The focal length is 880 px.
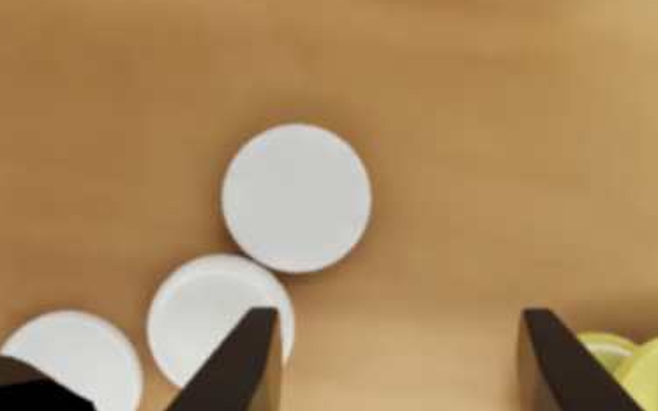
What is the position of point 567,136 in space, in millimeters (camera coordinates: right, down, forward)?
(46, -13, 169)

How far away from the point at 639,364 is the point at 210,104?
0.308 ft

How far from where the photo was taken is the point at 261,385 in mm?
111

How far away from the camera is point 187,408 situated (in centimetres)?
10.4

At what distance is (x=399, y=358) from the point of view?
177 millimetres

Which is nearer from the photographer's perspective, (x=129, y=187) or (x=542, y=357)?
(x=542, y=357)

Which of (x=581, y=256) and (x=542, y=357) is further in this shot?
(x=581, y=256)

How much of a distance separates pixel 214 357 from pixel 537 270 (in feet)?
0.27

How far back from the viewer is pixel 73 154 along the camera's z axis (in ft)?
0.57

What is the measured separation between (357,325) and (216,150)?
0.04 metres

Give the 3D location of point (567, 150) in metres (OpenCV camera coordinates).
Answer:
(0.046, -0.011, 0.170)

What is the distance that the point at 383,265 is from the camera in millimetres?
175

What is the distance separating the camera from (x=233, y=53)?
16.9cm

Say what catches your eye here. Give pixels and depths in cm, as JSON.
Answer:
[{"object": "white coin", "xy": [309, 179], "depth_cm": 16.8}]

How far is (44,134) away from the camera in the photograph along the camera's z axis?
0.17 metres

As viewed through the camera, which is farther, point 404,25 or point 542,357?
point 404,25

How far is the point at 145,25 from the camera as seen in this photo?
0.554 feet
